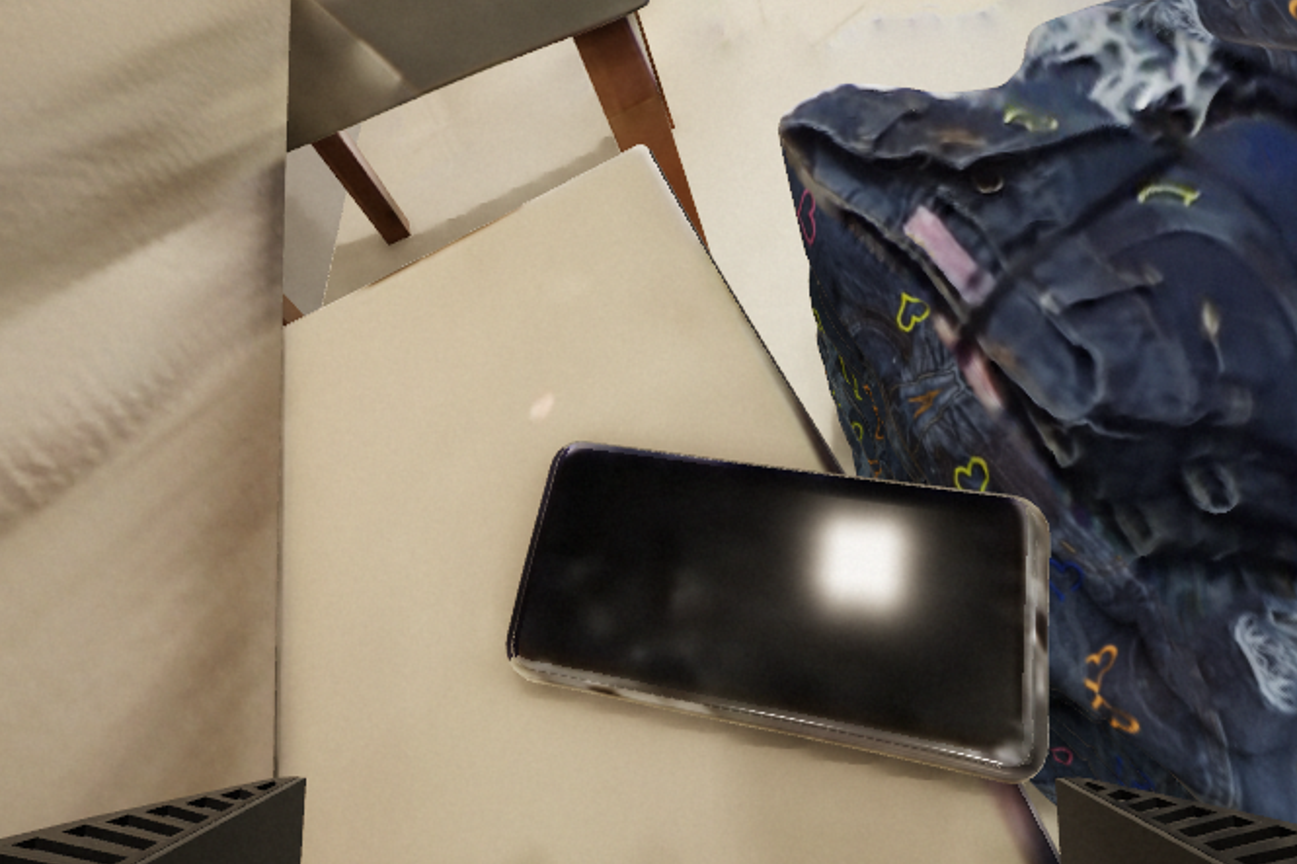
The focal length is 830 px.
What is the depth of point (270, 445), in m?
0.328
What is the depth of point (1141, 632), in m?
0.436
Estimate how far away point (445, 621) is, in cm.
27.2
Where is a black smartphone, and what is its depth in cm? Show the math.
Location: (668, 568)
Edge pixels: (530, 536), (1047, 647)
Size in the image = sqrt((1047 - 530)**2 + (647 - 536)**2) = 529 px
Actual size ~ 15.5 cm
Distance = focal length * actual size / size in the image = 830 * 15.5 / 529 = 24.3 cm
